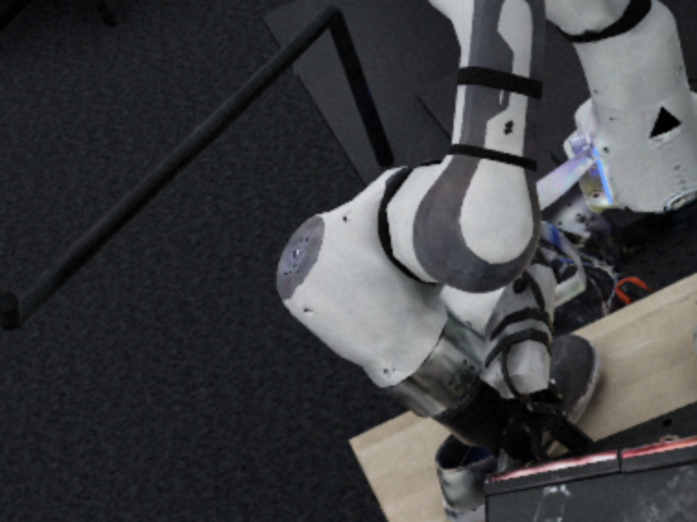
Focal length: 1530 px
The range from the camera to the spot at pixel <211, 388> is 3.1 m.
The photo places the spot at pixel <192, 362> at a depth of 3.1 m.
In camera coordinates, the spot at pixel <572, 390> has a depth of 1.5 m.
